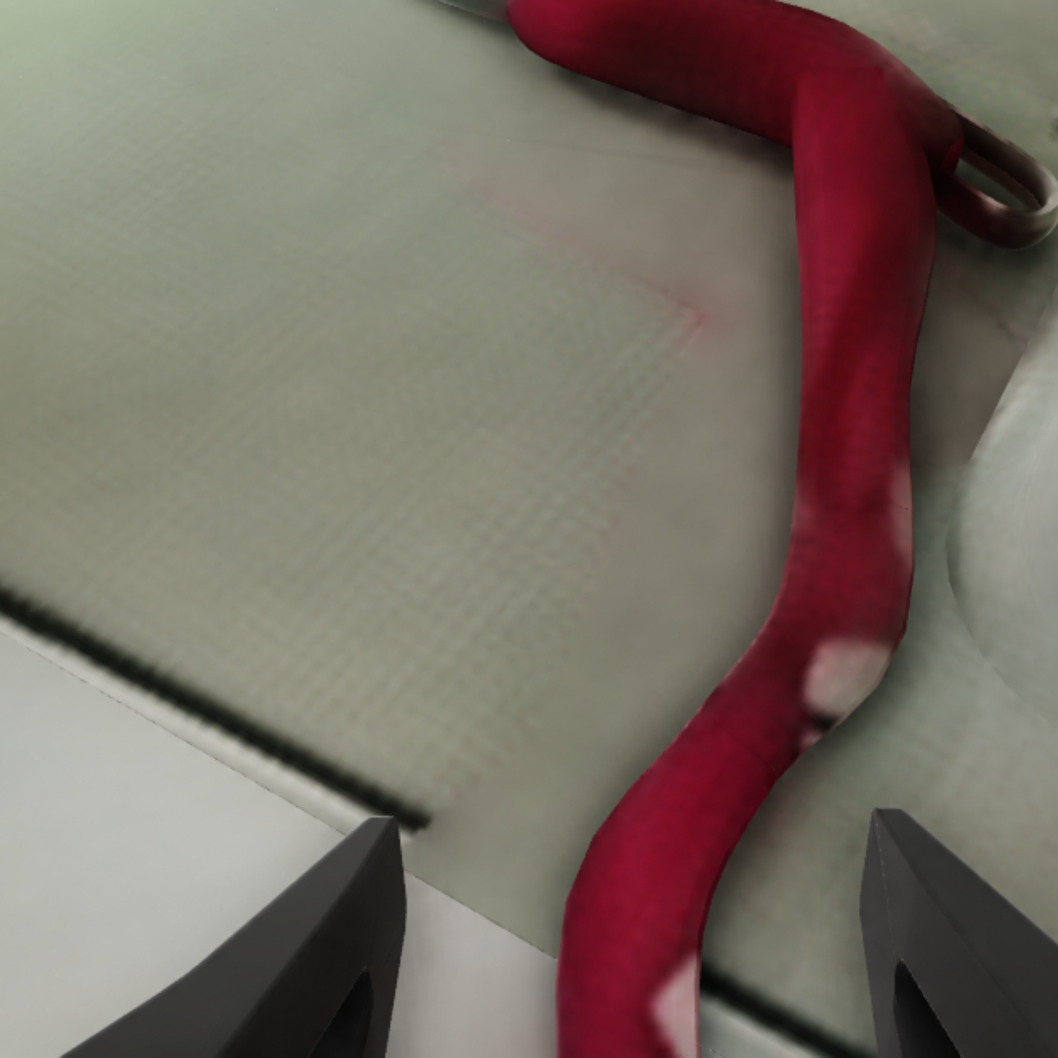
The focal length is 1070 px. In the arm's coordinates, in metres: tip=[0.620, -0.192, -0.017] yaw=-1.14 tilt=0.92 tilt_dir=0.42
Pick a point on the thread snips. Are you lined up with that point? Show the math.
Thread snips: at (702, 31)
Going straight down, the gripper lands at: (631, 874)
Error right in the image ≈ 0.008 m
Error up in the image ≈ 0.127 m
Image right, in the arm's axes = (cos(yaw), sin(yaw)) = (cos(-1.14), sin(-1.14)) = (0.418, -0.909)
Image up, in the arm's axes = (-sin(yaw), cos(yaw)) = (0.909, 0.418)
Move = error right × image right + error up × image up = 0.008 × (0.418, -0.909) + 0.127 × (0.909, 0.418) = (0.119, 0.046) m
Goal = tip + move = (0.620, -0.192) + (0.119, 0.046) = (0.739, -0.146) m
Length of the move = √(0.119² + 0.046²) = 0.128 m
Lined up (within 0.02 m)? 0.128 ≥ 0.02, so no
